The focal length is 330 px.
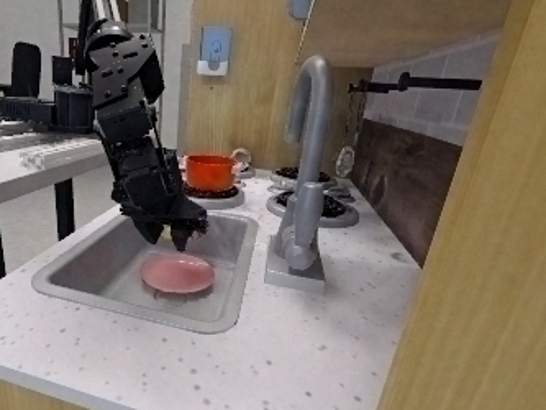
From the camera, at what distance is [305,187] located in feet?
0.939

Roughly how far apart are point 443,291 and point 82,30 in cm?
55.4

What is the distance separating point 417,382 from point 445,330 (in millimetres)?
26

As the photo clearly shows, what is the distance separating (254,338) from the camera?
0.247 meters

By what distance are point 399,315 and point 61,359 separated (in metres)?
0.267

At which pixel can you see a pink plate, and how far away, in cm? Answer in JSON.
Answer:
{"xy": [182, 266], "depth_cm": 44.4}

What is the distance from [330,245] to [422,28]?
23.4cm

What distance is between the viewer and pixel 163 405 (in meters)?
0.175

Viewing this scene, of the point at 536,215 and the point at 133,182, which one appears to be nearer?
the point at 536,215

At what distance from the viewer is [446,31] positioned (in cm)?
36.7

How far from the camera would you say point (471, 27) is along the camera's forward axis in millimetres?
346

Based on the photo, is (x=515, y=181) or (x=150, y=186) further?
(x=150, y=186)

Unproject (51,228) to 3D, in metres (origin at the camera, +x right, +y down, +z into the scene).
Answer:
(-1.251, 0.133, 1.574)

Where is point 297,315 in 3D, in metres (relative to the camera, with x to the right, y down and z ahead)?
(0.010, 0.090, 0.287)

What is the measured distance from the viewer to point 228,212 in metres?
0.496

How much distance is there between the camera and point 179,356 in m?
0.211

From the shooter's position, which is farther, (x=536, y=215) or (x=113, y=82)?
(x=113, y=82)

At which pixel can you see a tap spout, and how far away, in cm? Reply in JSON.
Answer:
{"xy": [320, 110], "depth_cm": 31.6}

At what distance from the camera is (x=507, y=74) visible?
0.400ft

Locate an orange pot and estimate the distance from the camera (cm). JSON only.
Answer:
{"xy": [197, 169], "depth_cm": 50.4}
